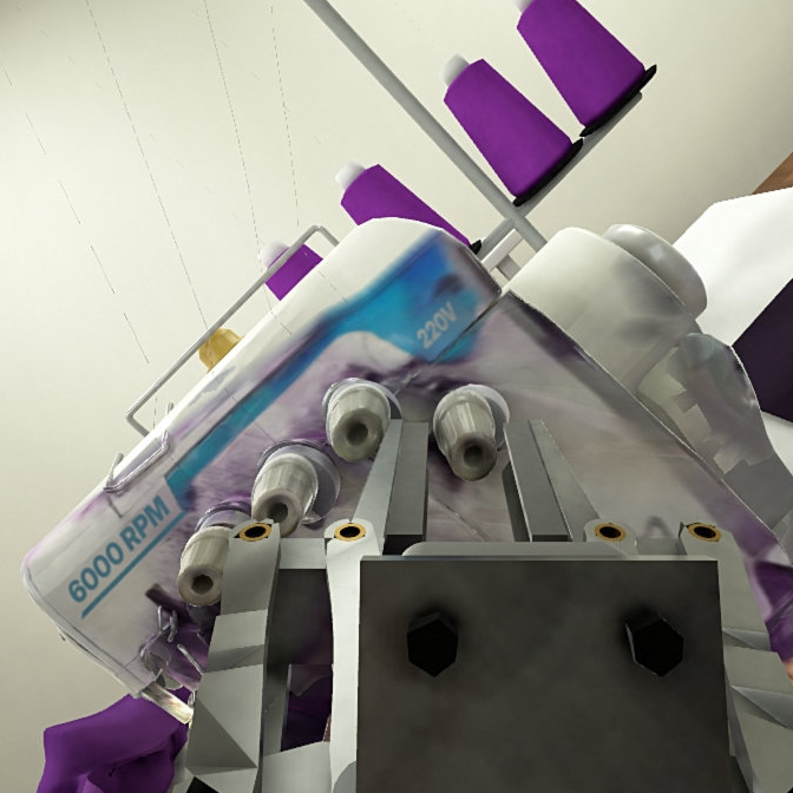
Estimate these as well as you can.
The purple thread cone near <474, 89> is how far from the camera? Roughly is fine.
50 centimetres.

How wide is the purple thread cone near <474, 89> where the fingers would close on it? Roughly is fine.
Close to 6 centimetres.

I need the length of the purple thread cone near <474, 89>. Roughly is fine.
It comes to about 13 centimetres.

